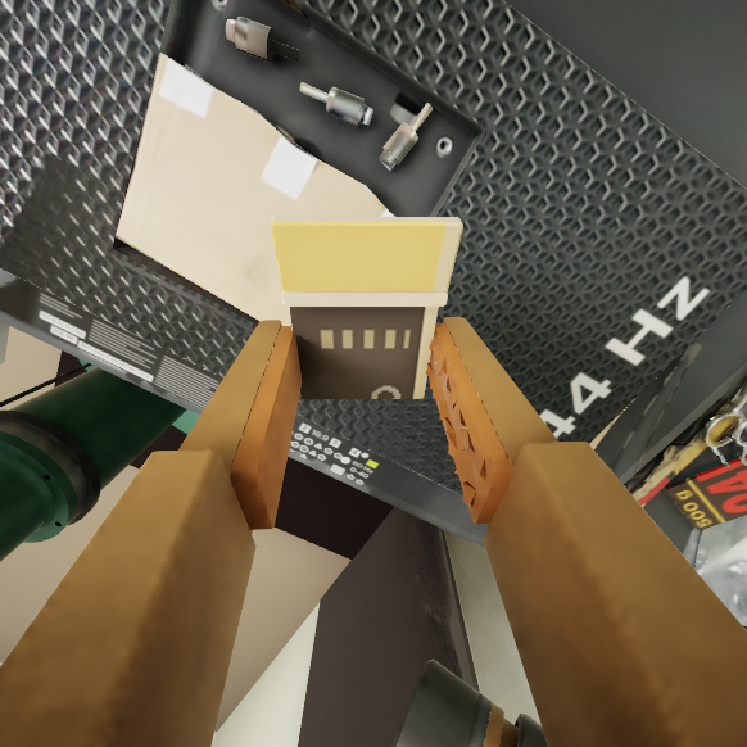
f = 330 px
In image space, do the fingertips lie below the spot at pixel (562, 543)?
no

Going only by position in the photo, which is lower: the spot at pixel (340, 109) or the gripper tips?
the gripper tips

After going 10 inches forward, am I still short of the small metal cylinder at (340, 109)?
no

